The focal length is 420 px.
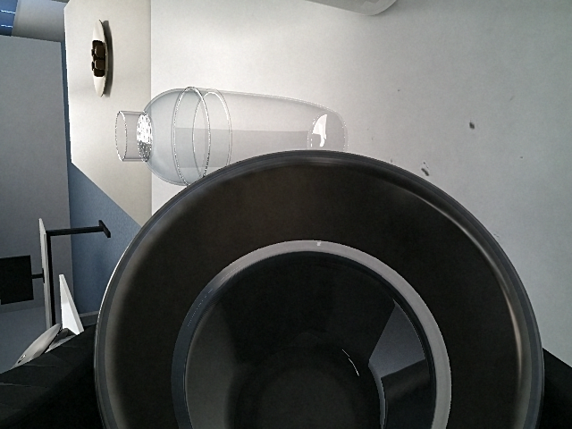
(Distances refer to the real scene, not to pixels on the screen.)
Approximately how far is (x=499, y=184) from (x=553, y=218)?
0.042 m

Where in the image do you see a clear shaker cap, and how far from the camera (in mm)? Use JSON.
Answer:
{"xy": [161, 136], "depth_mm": 325}

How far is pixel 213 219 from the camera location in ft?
0.380

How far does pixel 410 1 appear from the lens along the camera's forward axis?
0.349 m

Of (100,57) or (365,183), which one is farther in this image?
(100,57)

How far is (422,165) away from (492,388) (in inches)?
11.09

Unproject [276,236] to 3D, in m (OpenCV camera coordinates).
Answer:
(-0.003, 0.007, 0.135)

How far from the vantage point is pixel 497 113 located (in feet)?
0.966

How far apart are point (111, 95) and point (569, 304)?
4.468 feet

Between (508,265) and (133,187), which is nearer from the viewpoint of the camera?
(508,265)

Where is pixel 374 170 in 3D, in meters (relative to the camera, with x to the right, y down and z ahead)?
(0.023, -0.012, 0.111)

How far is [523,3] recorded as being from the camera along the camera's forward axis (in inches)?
10.82

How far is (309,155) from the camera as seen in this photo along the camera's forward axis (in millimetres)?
113

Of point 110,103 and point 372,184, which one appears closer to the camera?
point 372,184

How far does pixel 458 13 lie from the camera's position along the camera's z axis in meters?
0.313

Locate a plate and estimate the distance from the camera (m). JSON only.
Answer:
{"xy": [97, 27], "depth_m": 1.361}

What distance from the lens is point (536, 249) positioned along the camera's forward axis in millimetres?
279

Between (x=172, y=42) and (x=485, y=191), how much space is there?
2.358 ft

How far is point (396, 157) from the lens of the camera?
1.226 feet
